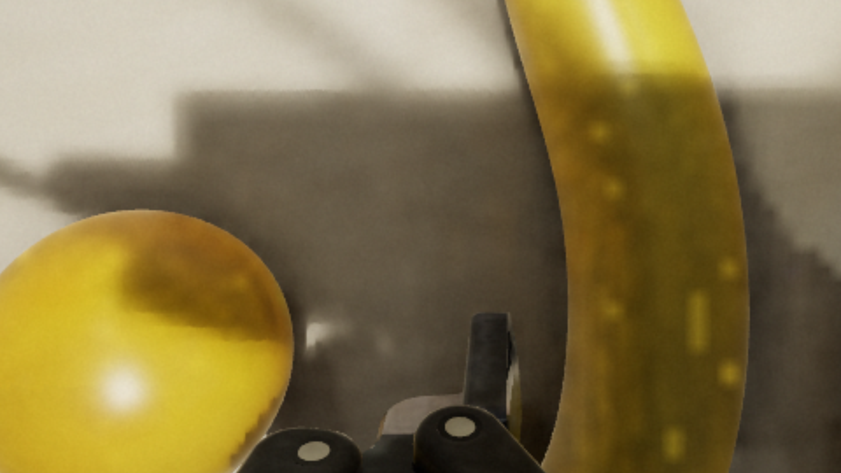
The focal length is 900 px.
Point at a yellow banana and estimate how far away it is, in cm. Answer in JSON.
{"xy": [617, 27], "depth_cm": 15.8}
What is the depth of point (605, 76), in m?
0.159
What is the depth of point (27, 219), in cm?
19.9
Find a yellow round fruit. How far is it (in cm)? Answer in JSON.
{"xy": [174, 360], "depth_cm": 15.3}
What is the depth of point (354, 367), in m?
0.206
